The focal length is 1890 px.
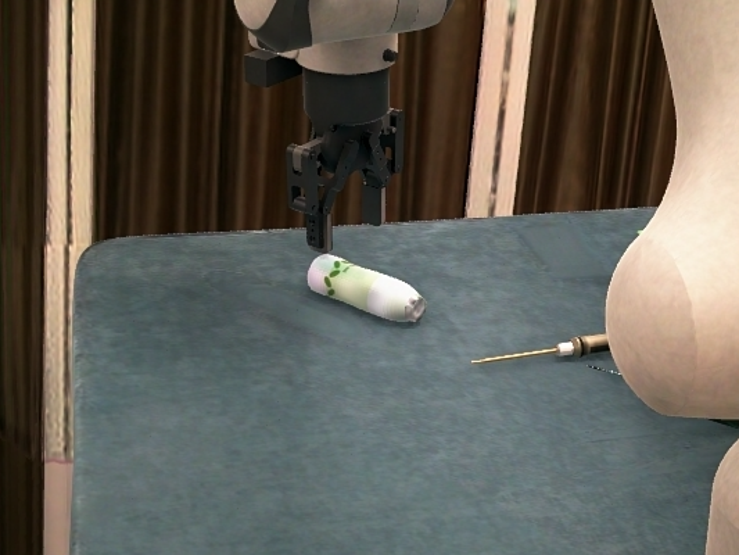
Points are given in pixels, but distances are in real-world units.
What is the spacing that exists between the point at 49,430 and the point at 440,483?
932 millimetres

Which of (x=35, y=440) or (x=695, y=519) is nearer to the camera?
(x=695, y=519)

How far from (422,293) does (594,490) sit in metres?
0.355

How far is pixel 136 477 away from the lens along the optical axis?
4.796 ft

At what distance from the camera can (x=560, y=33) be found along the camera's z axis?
2.169m

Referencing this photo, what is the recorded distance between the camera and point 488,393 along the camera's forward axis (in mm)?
1584

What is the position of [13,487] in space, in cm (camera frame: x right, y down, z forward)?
(-42.6, 25.1, 226.7)

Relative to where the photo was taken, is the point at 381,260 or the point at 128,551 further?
the point at 381,260

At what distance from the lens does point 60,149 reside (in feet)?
6.916

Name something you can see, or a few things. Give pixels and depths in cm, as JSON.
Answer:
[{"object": "bronze-grey screwdriver", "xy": [599, 342], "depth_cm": 163.7}]

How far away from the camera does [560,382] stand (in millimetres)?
1602

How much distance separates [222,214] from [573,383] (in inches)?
28.03

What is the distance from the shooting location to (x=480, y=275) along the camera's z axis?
1783 millimetres

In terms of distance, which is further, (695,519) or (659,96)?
(659,96)

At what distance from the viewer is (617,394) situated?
1583mm

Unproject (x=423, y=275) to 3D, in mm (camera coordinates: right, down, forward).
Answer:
(51, -2, 1782)

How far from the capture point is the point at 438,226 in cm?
188.0

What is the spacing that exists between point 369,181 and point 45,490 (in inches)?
31.64
